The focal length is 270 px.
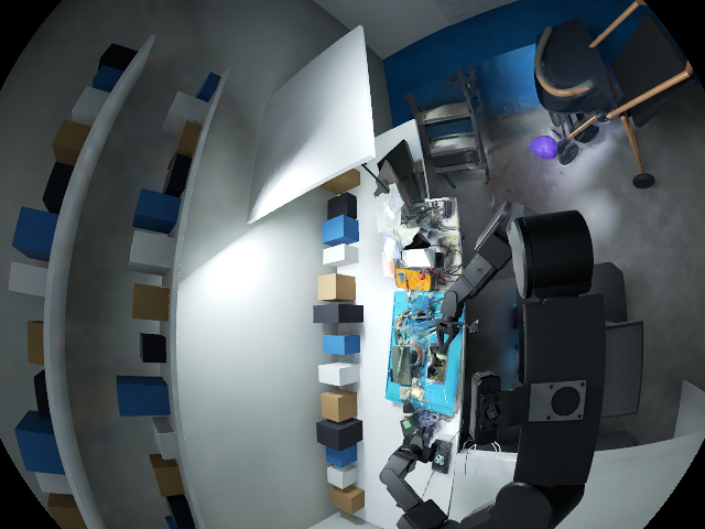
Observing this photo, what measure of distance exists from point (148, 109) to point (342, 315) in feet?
3.93

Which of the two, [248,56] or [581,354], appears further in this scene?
[248,56]

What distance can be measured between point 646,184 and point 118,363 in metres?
2.57

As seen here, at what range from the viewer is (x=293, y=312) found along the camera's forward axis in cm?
116.9

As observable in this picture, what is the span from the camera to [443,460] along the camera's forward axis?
830mm

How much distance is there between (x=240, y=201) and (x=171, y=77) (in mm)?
692

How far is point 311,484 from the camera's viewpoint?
3.346 ft

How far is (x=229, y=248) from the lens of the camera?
0.98 m

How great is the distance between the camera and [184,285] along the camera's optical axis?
2.696 feet

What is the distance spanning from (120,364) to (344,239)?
3.519 feet

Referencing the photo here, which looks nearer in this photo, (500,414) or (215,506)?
(500,414)

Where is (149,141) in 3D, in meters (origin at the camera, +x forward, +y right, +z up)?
(0.746, -0.768, 0.464)

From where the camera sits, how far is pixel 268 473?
883mm

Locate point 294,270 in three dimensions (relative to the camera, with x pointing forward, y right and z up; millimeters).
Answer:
(1212, -263, -28)

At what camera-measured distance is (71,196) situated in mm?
406

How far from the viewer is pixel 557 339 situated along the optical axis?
0.26 meters
